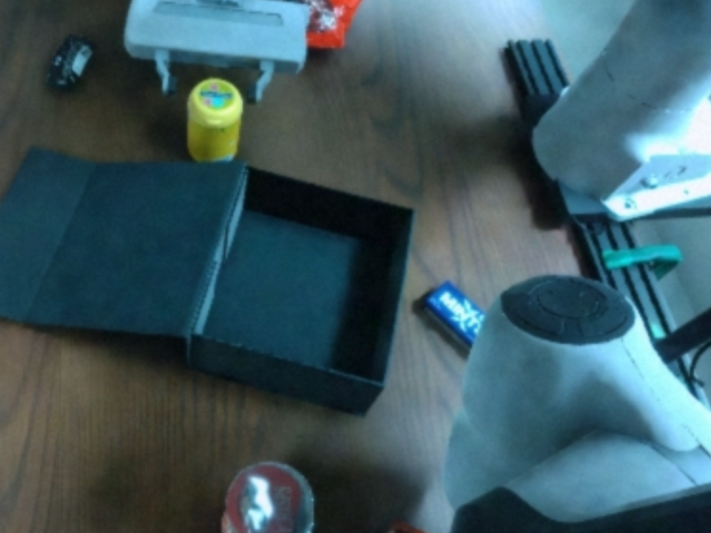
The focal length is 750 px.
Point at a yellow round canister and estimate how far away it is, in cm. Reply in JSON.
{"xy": [216, 98], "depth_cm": 78.3}
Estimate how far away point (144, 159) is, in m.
0.849
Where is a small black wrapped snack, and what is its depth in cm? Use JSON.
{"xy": [58, 79], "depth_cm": 87.7}
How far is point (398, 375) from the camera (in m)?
0.750
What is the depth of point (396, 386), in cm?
74.4
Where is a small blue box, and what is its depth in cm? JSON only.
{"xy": [453, 300], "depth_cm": 77.4}
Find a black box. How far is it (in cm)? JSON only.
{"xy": [281, 247], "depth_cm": 80.5}
